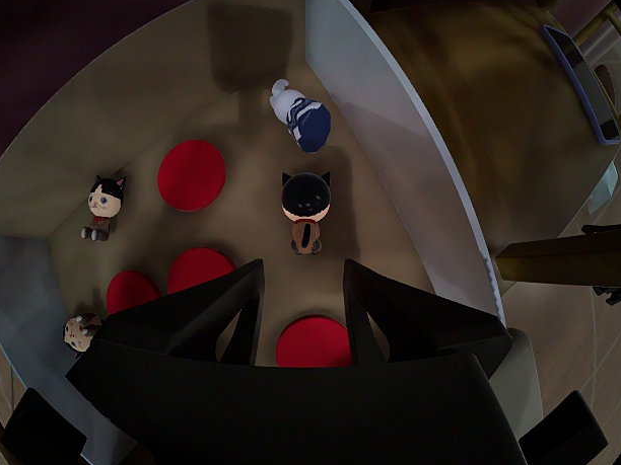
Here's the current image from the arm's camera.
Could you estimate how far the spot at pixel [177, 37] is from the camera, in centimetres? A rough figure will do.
about 9 cm

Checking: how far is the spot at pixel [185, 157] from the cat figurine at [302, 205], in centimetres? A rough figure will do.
about 8 cm

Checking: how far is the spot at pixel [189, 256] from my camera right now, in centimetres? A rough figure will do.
about 14 cm

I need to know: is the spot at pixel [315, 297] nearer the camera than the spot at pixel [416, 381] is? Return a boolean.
false

